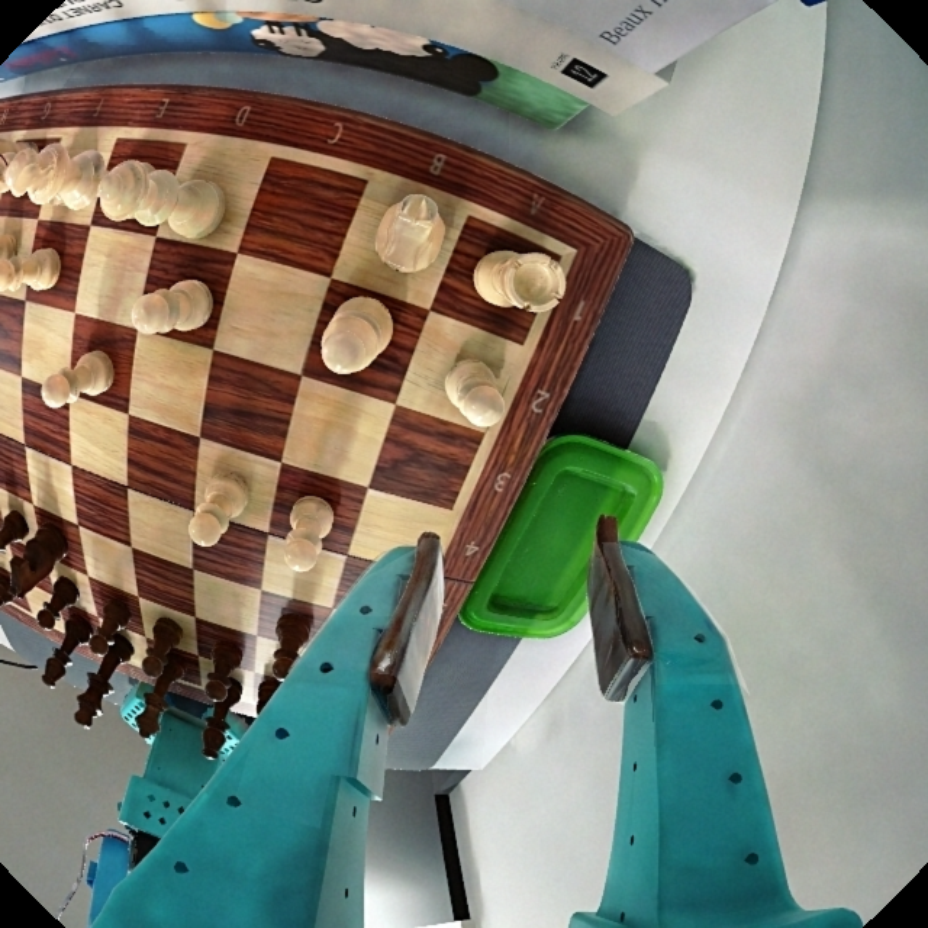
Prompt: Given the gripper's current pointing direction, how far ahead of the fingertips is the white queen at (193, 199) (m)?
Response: 0.06m.

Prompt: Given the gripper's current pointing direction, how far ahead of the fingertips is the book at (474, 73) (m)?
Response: 0.09m.

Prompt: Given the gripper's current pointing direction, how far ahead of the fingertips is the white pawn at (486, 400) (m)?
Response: 0.04m.

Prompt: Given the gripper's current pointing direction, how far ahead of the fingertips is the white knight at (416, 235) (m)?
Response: 0.04m.

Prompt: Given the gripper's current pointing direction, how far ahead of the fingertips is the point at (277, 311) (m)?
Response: 0.06m.

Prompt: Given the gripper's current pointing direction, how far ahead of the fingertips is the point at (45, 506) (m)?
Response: 0.03m.

